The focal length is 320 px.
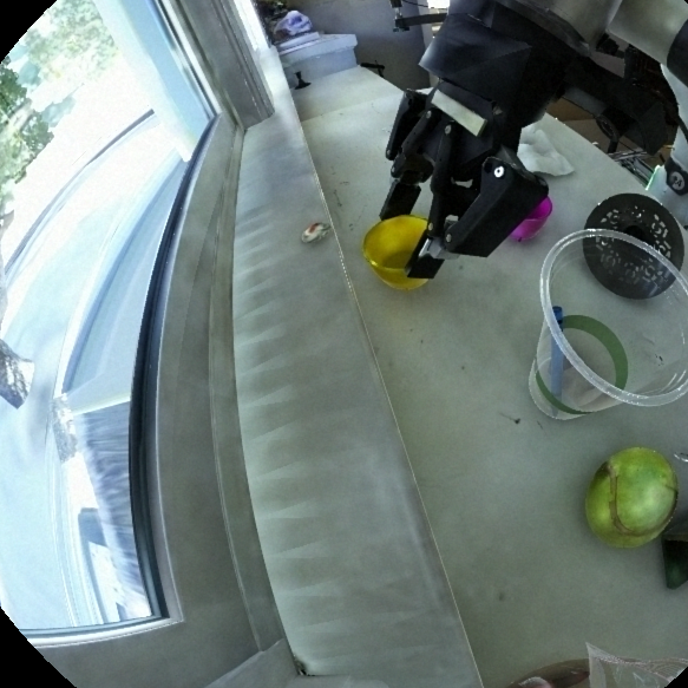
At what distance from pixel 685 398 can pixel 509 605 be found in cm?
21.3

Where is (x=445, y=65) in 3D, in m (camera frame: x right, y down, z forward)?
(0.044, -0.130, 0.101)

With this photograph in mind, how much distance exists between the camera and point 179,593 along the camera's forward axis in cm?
7.7

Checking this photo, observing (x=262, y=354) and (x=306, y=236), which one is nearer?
(x=262, y=354)

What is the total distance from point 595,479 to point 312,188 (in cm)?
30.1

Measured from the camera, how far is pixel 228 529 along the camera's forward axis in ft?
0.395

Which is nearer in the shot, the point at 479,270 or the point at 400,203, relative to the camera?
the point at 400,203

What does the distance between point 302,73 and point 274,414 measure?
6.104 ft

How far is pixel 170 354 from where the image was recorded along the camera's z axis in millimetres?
133

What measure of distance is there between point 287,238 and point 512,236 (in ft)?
0.656

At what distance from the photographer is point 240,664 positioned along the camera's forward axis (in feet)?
0.246

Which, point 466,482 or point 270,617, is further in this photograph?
point 466,482

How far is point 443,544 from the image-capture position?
0.169 m

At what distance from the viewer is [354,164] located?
0.378 metres

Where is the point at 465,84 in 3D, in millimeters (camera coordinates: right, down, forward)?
(53, -120, 103)

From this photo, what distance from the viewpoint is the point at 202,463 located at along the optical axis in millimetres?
127

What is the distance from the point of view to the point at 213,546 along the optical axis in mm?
107
